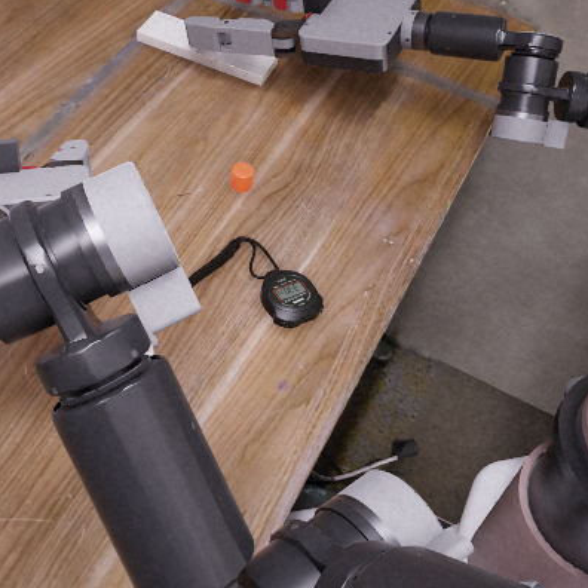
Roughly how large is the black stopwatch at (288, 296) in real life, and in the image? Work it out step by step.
True size ≈ 6.0 cm
Edge pixels: (266, 311), (311, 282)
Apparent size = √((311 - 266)² + (311 - 282)²) = 54 px
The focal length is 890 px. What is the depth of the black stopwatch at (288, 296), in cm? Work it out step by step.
Depth = focal length × true size / apparent size = 890 × 6.0 / 54 = 98.9 cm
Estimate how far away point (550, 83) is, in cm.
99.0
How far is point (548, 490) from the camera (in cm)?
81.2
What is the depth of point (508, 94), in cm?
100.1
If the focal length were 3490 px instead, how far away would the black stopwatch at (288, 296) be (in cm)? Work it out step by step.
Depth = focal length × true size / apparent size = 3490 × 6.0 / 54 = 387.8 cm
